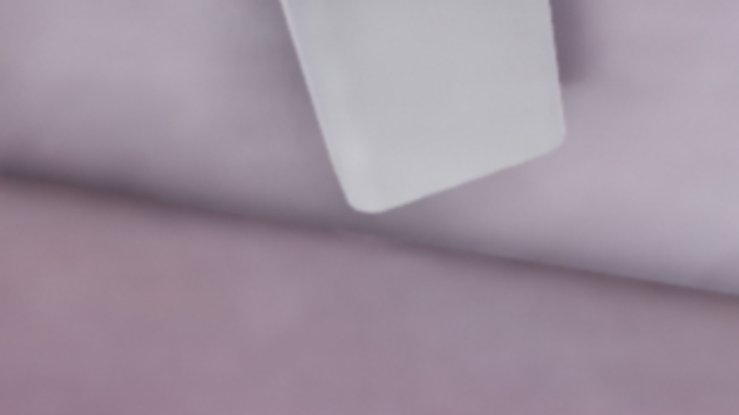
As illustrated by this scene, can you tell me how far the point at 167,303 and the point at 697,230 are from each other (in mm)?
141

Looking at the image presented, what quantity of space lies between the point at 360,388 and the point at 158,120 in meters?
0.063

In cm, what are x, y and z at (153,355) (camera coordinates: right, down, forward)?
(-3.5, 2.4, 17.2)

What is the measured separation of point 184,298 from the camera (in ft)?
0.612

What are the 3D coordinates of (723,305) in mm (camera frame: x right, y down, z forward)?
(95, 26, 270)

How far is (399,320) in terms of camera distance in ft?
0.679

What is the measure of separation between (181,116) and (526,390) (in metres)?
0.086

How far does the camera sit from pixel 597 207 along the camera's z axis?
24.4cm

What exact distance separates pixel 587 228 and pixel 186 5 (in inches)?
4.47

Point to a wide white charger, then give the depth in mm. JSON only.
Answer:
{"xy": [428, 85], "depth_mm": 172}

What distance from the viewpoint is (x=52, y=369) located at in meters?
0.161

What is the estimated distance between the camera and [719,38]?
222mm

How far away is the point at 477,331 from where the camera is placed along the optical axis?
0.214 m

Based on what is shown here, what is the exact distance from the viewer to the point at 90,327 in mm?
172

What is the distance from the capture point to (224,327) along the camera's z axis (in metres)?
0.185
